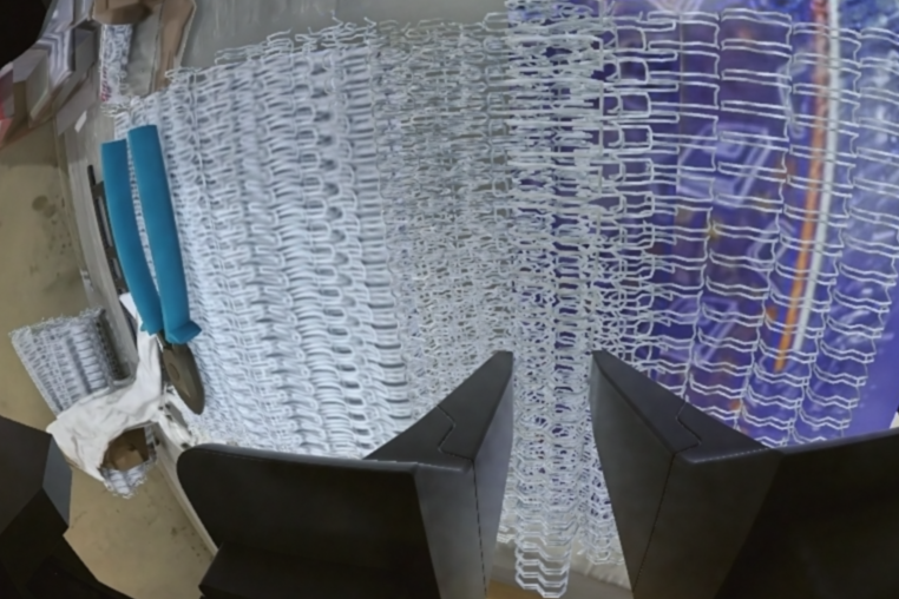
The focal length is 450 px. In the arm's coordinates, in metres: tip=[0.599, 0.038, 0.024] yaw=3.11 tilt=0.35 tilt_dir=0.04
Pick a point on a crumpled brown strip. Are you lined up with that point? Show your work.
Crumpled brown strip: at (176, 33)
Where the gripper would land: (579, 317)
Gap right in the picture ≈ -0.208 m
Gap up in the picture ≈ 0.128 m
Picture right, in the arm's axes = (cos(yaw), sin(yaw)) = (cos(3.11), sin(3.11)) = (-1.000, 0.032)
Picture up, in the arm's axes = (-sin(yaw), cos(yaw)) = (-0.032, -1.000)
Move = gap right × picture right + gap up × picture up = -0.208 × (-1.000, 0.032) + 0.128 × (-0.032, -1.000) = (0.204, -0.135) m
New position = tip + move = (0.599, 0.038) + (0.204, -0.135) = (0.803, -0.097) m
Distance to move = √(0.204² + (-0.135)²) = 0.245 m
Lined up (within 0.02 m)? 0.245 ≥ 0.02, so no
